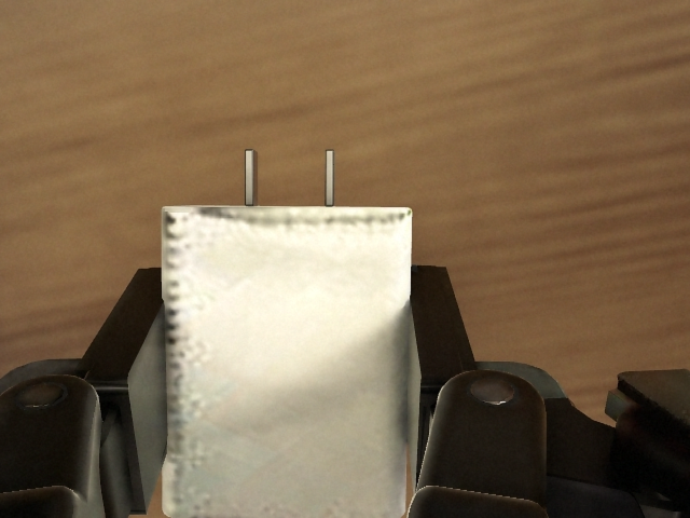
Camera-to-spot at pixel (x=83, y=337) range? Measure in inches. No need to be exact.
The camera is 7 in from the spot at pixel (x=83, y=337).
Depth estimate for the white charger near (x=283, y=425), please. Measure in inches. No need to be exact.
4 in or so.
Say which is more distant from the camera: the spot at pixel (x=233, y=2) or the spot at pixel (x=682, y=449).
The farther one is the spot at pixel (x=233, y=2).
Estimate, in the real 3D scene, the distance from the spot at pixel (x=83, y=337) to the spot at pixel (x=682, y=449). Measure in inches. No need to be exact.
About 6 in.
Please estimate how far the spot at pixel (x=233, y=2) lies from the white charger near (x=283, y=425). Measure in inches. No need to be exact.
roughly 4 in
